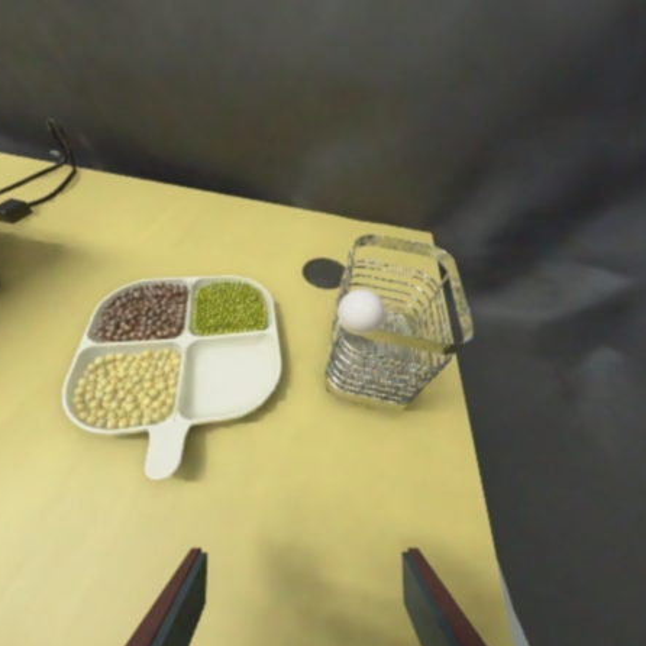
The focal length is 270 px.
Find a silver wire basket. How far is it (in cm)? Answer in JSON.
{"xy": [378, 367], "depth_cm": 25.6}
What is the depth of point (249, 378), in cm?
24.0
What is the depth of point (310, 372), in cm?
25.2
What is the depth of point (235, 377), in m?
0.24
